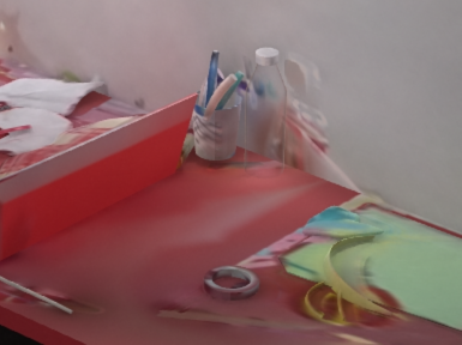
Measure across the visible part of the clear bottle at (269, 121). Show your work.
Physical span: about 5.9 cm
Opposite edges: (244, 120), (285, 122)
Apparent span = sqrt((285 - 244)^2 + (122 - 120)^2) = 41 px
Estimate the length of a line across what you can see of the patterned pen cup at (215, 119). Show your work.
Physical span: about 13.3 cm
Opposite edges: (210, 160), (221, 72)
Apparent span = sqrt((221 - 210)^2 + (160 - 72)^2) = 89 px
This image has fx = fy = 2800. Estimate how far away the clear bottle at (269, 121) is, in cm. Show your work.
Distance from the camera = focal length * physical span / apparent span = 2800 * 5.9 / 41 = 402.9 cm
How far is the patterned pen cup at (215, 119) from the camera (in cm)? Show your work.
Distance from the camera = focal length * physical span / apparent span = 2800 * 13.3 / 89 = 418.4 cm
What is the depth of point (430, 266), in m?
3.878
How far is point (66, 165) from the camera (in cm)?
393.7
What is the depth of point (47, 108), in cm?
433.2
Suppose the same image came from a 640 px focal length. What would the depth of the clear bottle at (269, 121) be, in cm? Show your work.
Distance from the camera = focal length * physical span / apparent span = 640 * 5.9 / 41 = 92.1 cm
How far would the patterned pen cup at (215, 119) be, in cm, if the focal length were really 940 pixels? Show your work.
Distance from the camera = focal length * physical span / apparent span = 940 * 13.3 / 89 = 140.5 cm
